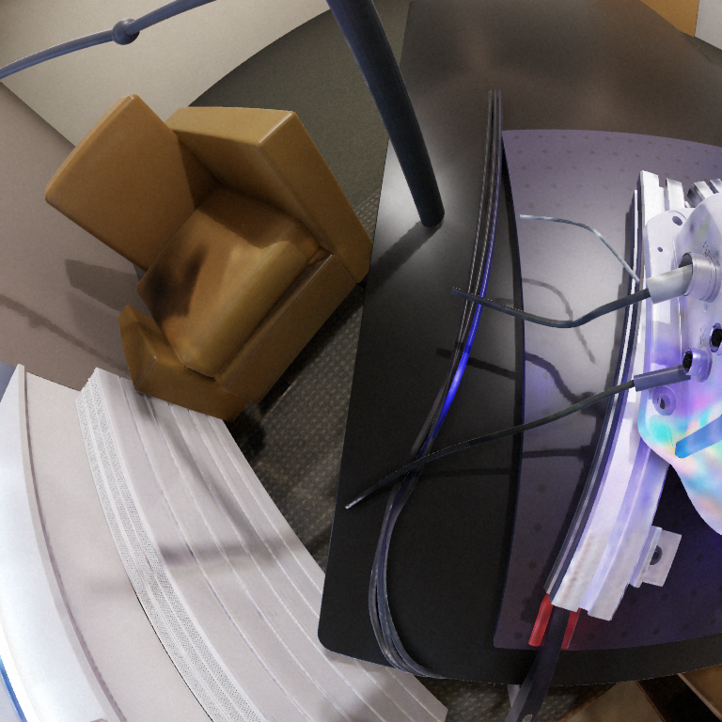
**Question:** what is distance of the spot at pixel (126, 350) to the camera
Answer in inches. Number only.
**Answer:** 32

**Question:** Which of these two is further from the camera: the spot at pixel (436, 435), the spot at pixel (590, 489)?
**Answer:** spot at pixel (436, 435)

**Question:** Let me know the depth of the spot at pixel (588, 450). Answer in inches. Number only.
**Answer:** 8

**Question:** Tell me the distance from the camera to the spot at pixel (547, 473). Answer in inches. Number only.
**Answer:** 8

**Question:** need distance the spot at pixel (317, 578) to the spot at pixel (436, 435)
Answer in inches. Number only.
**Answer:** 27

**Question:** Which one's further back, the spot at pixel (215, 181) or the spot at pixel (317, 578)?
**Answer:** spot at pixel (215, 181)

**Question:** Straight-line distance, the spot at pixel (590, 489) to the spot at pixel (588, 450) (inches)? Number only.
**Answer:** 1

